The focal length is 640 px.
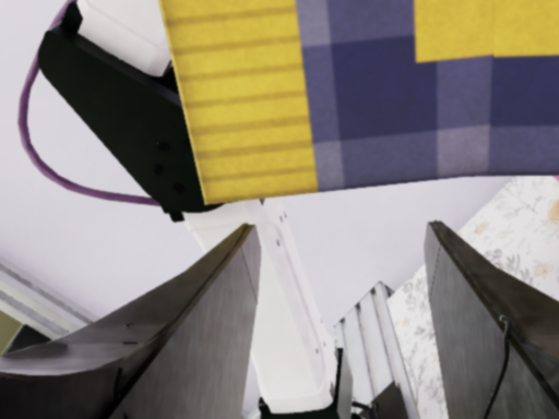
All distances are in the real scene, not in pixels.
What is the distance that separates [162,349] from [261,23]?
0.10m

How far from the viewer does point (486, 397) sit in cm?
9.1

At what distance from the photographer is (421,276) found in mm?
743

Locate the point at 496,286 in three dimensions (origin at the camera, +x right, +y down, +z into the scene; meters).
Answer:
(0.033, 0.012, 0.095)

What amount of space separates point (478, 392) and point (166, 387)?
48 millimetres

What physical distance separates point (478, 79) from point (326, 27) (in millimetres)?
41

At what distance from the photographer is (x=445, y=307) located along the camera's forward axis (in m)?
0.12

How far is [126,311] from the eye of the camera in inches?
3.70

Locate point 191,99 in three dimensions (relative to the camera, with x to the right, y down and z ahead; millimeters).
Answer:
(-22, -28, 164)

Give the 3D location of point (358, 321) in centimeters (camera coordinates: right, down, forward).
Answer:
(10.4, 14.5, 81.5)

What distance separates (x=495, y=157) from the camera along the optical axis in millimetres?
170

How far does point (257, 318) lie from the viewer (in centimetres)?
44.8

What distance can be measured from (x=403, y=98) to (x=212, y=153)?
0.05 m

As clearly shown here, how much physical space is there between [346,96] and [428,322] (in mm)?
548

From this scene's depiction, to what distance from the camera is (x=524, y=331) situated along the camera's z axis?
0.08m

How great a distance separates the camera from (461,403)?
4.37 inches

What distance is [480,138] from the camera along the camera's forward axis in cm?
16.7
